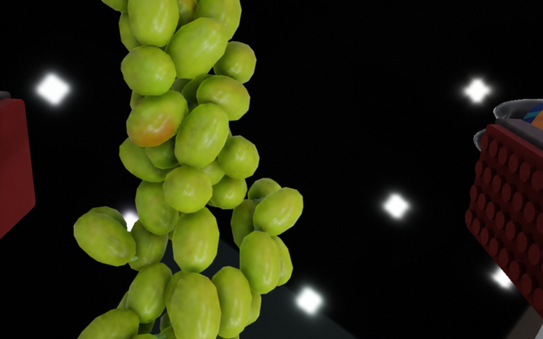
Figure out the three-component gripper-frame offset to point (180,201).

33 millimeters left, then 50 millimeters down, then 84 millimeters forward

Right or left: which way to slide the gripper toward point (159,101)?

left

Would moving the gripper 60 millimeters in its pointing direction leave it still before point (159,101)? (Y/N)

Y

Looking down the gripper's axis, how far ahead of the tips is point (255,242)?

107 millimeters

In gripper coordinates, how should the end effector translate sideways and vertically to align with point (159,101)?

41 millimeters left, then 12 millimeters down

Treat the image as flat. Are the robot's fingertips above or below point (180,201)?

above

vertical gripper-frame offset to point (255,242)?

82 millimeters down

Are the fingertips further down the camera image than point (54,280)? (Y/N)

N

